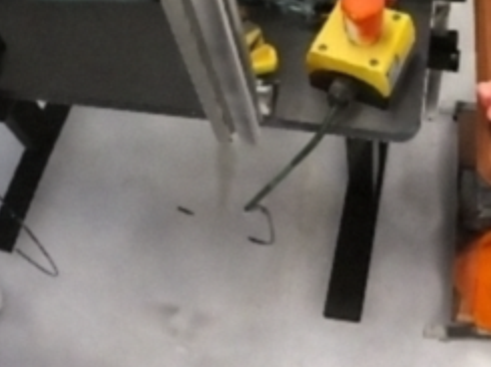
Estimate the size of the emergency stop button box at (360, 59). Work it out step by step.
Actual size ≈ 10.1 cm
Edge pixels: (334, 104), (389, 10)
Size in pixels = √((389 − 334)² + (104 − 10)²) = 109 px
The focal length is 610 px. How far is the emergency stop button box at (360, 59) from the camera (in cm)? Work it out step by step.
Distance from the camera = focal length × actual size ÷ size in pixels = 610 × 10.1 ÷ 109 = 56.5 cm
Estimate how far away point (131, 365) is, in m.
1.128
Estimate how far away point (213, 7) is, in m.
0.396
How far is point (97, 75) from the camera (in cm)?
60.6
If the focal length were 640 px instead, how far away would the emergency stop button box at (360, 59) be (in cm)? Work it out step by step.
Distance from the camera = focal length × actual size ÷ size in pixels = 640 × 10.1 ÷ 109 = 59.3 cm
